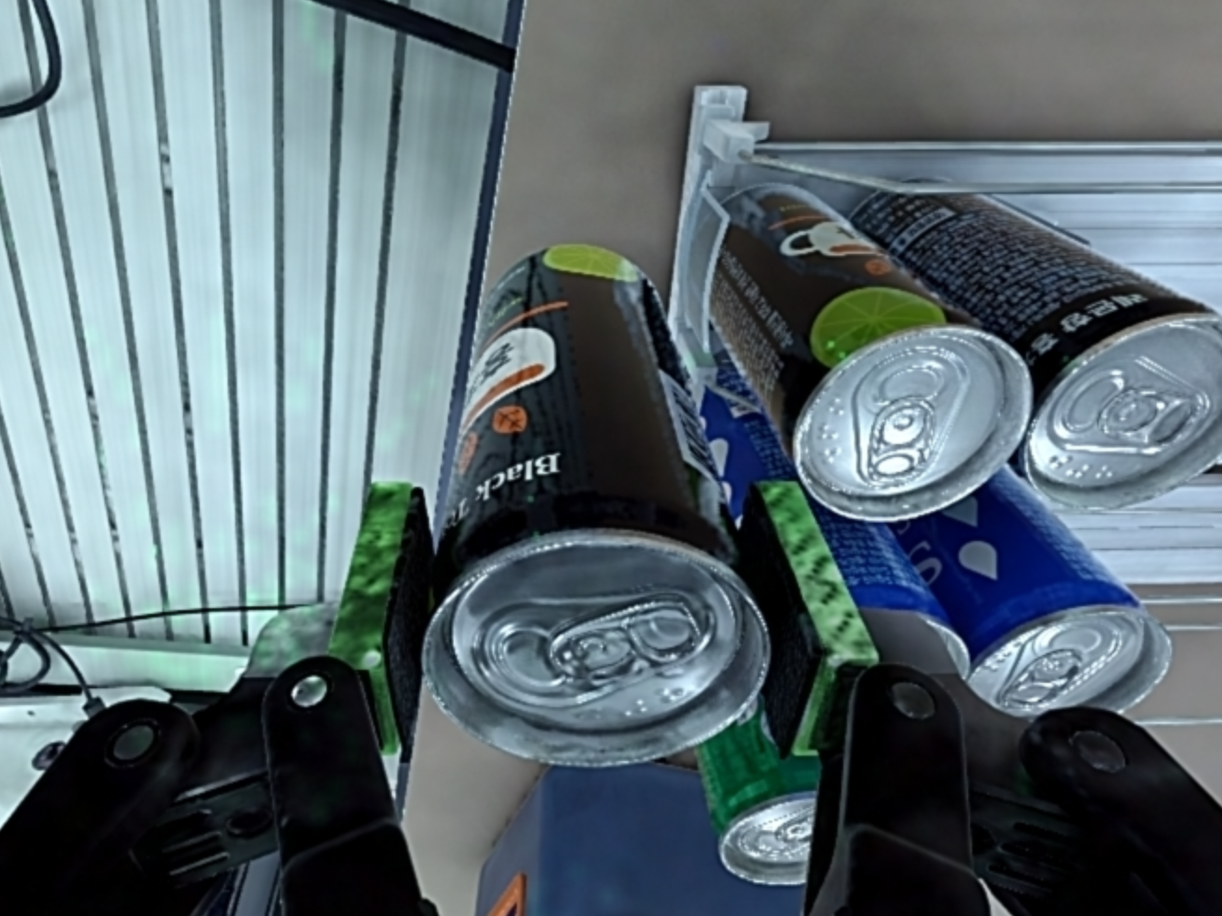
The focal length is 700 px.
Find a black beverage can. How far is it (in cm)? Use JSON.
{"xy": [584, 409], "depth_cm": 11.7}
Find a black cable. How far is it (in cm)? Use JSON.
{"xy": [446, 40], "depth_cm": 31.3}
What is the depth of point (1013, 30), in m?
0.232
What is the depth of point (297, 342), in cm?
43.6
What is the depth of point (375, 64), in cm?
35.5
